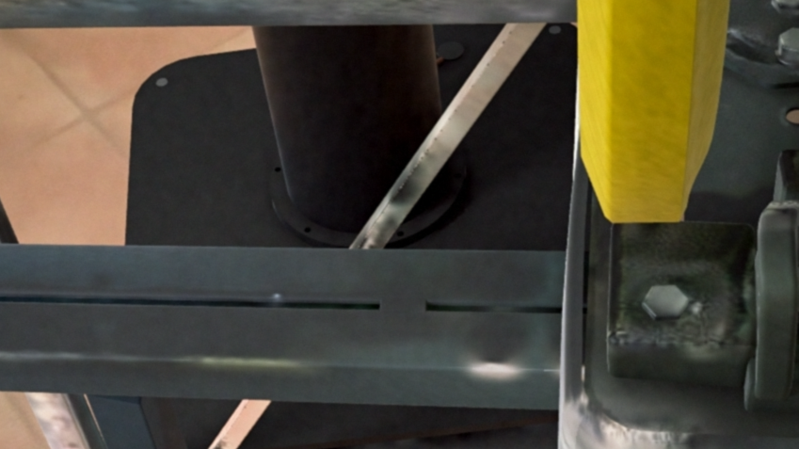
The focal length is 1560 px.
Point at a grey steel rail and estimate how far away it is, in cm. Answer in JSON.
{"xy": [67, 293], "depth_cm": 69.5}
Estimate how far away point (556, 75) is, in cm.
160.2
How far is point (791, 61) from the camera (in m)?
0.641
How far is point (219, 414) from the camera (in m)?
1.371
